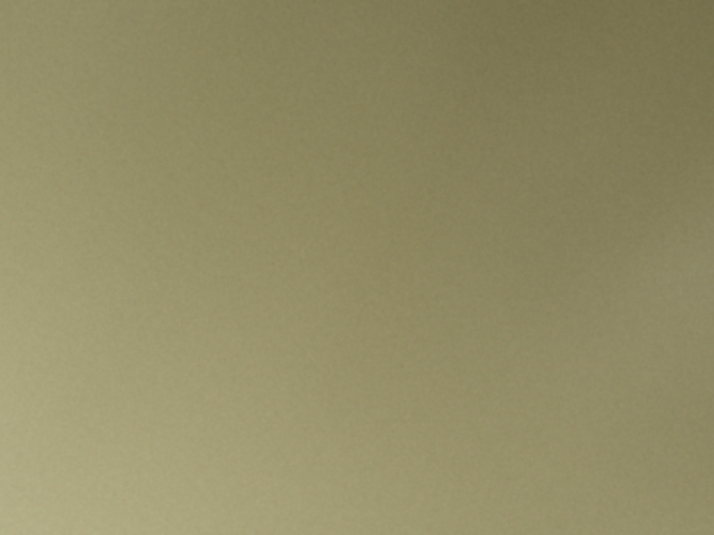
distance camera pixel column 339, row 179
Give it in m.
2.8
Estimate depth: pixel column 167, row 356. Give it in m.
3.1
Depth to pixel column 203, row 421, please. Give it in m.
3.1
Determine whether pixel column 278, row 70 is located at a distance greater than 4.2 m from the camera.
No.
